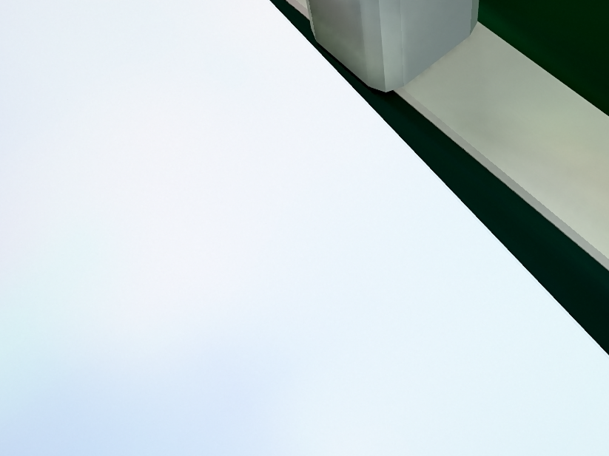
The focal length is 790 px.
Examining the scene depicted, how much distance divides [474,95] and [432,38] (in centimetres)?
2.3

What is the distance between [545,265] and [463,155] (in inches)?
1.67

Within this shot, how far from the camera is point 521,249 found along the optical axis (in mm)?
224

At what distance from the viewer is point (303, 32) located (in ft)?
0.894

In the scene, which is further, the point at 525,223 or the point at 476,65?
the point at 476,65

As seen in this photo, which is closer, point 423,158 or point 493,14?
point 423,158

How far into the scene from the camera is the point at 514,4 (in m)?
0.271

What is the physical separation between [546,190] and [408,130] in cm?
4.6

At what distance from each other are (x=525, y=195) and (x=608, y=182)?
0.024 meters

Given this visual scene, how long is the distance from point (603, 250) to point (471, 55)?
78 millimetres

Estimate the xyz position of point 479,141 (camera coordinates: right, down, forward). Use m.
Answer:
(0.053, -0.026, 0.241)

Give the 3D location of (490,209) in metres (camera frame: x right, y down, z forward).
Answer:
(0.054, -0.005, 0.231)

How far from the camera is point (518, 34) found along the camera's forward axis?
265mm

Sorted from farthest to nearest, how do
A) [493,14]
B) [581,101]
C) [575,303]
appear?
[493,14], [581,101], [575,303]

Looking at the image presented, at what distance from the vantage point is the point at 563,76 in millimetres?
255

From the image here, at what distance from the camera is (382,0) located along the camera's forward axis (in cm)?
21.7

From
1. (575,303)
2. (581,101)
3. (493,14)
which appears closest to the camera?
(575,303)

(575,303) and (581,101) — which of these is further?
(581,101)

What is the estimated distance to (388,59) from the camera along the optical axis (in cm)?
24.0

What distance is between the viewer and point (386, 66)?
0.242 m

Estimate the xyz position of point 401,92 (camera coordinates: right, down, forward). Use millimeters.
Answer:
(31, -44, 254)

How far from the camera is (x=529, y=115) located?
0.242 meters
